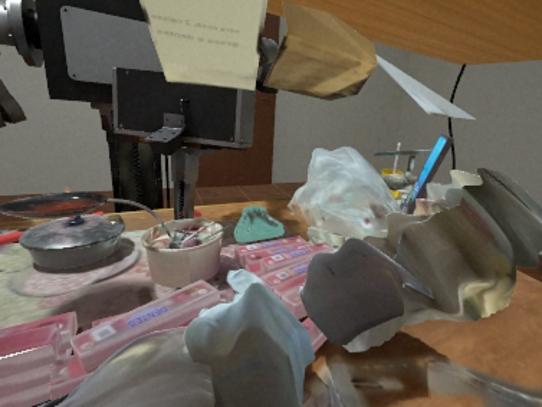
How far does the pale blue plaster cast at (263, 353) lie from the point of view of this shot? 0.178m.
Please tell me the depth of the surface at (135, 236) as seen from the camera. 0.441m.
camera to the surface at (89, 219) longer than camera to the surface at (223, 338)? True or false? True.
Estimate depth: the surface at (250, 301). 0.208m.
